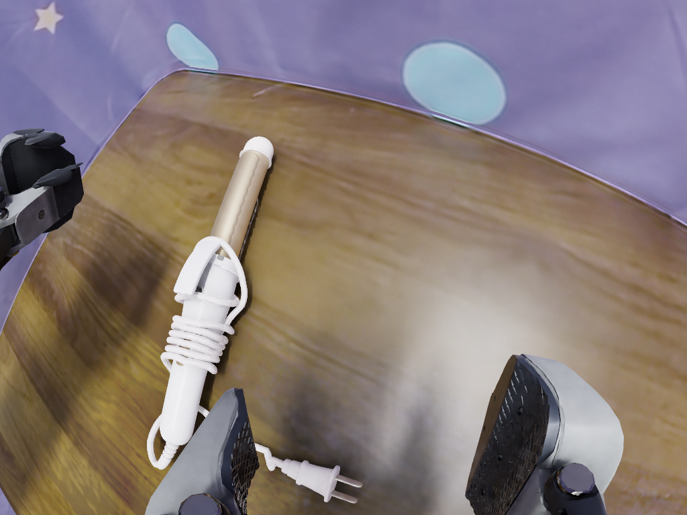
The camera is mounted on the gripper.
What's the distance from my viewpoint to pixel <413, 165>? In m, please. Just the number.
0.28
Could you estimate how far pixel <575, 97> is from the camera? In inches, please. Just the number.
8
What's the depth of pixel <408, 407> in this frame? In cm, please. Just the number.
21
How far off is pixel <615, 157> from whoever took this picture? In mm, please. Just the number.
217
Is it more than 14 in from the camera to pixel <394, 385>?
No.
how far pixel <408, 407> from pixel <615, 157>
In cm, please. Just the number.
25
